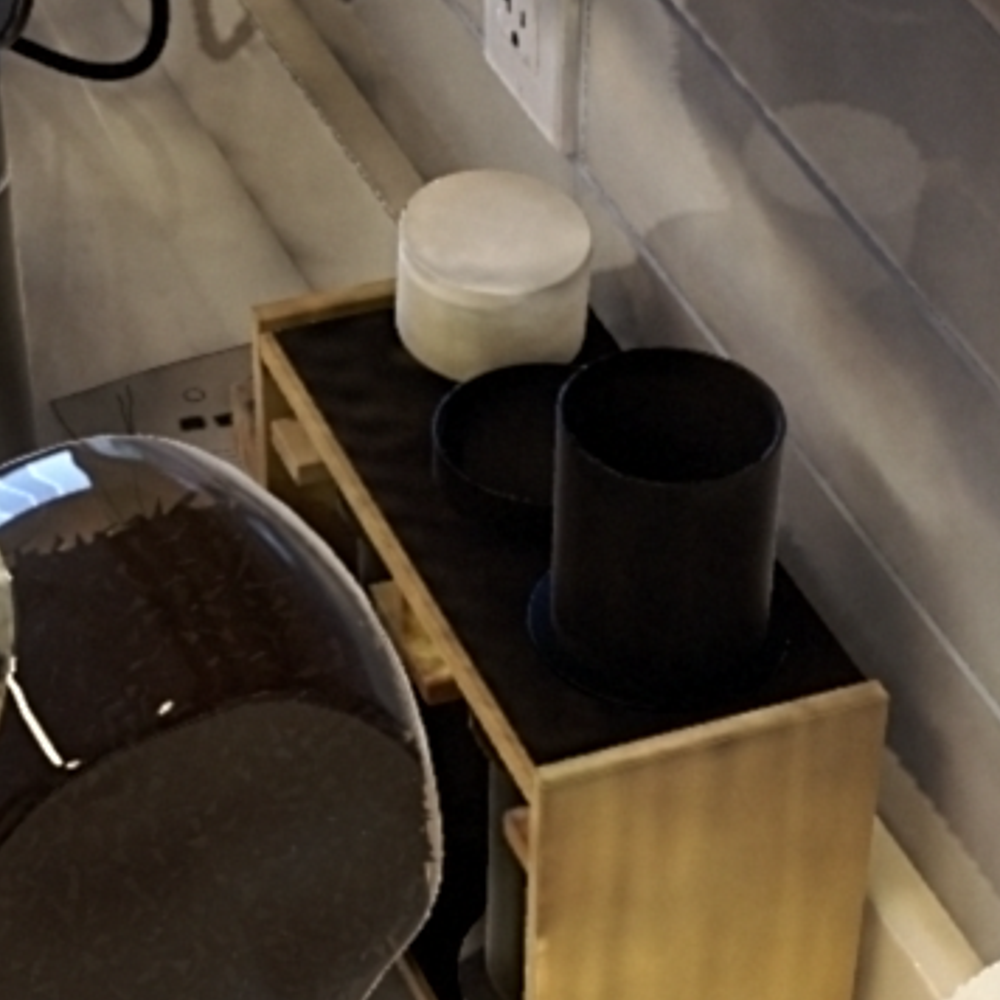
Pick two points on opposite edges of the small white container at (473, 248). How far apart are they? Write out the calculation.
Real size ≈ 6.4 cm
Edges: (398, 276), (589, 276)
Apparent size = 589 − 398 = 191 px
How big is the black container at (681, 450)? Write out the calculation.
Real size ≈ 11.3 cm
Edges: (658, 345), (658, 713)
Apparent size = 713 − 345 = 368 px
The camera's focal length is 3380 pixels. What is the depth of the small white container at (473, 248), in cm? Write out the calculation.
Distance from the camera = focal length × real size ÷ apparent size = 3380 × 6.4 ÷ 191 = 113.3 cm
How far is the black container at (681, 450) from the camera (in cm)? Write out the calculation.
Distance from the camera = focal length × real size ÷ apparent size = 3380 × 11.3 ÷ 368 = 103.8 cm
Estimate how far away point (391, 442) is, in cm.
112.7
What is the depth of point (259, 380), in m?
1.179
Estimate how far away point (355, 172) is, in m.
1.404
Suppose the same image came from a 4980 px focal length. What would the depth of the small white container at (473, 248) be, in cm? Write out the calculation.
Distance from the camera = focal length × real size ÷ apparent size = 4980 × 6.4 ÷ 191 = 166.9 cm
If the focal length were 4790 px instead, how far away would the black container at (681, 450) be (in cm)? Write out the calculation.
Distance from the camera = focal length × real size ÷ apparent size = 4790 × 11.3 ÷ 368 = 147.1 cm
